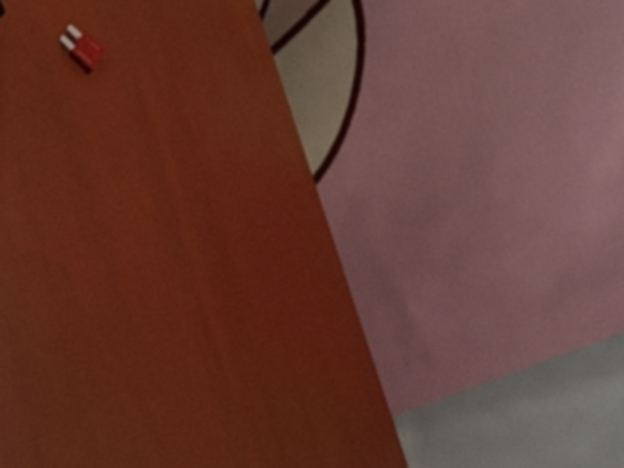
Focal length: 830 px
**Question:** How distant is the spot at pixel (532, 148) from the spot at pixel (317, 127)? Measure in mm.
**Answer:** 144

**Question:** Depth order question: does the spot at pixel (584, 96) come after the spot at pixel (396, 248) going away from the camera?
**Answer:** No

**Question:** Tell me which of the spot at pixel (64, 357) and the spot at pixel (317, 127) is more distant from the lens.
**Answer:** spot at pixel (317, 127)

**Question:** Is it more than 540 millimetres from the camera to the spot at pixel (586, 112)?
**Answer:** No

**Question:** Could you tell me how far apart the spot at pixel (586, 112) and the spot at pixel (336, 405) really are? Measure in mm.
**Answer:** 189

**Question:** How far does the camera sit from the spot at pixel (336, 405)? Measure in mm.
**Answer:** 428

